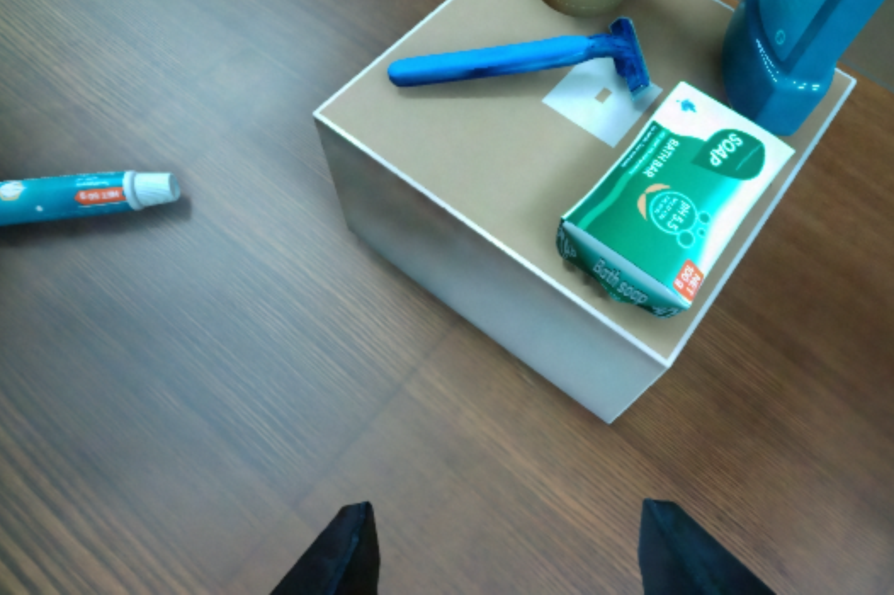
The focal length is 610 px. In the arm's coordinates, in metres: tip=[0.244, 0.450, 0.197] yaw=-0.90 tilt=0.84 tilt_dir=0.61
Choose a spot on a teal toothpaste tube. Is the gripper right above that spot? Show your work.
Teal toothpaste tube: at (89, 196)
Spot straight below the gripper: (471, 550)
Error right in the picture ≈ -0.203 m
Error up in the picture ≈ 0.179 m
Picture right, in the arm's axes = (cos(yaw), sin(yaw)) = (cos(-0.90), sin(-0.90)) = (0.622, -0.783)
Picture up, in the arm's axes = (-sin(yaw), cos(yaw)) = (0.783, 0.622)
Move = error right × picture right + error up × picture up = -0.203 × (0.622, -0.783) + 0.179 × (0.783, 0.622) = (0.014, 0.270) m
Goal = tip + move = (0.244, 0.450) + (0.014, 0.270) = (0.258, 0.720) m
Distance to move = √(0.014² + 0.270²) = 0.270 m
Lined up (within 0.02 m)? 0.270 ≥ 0.02, so no
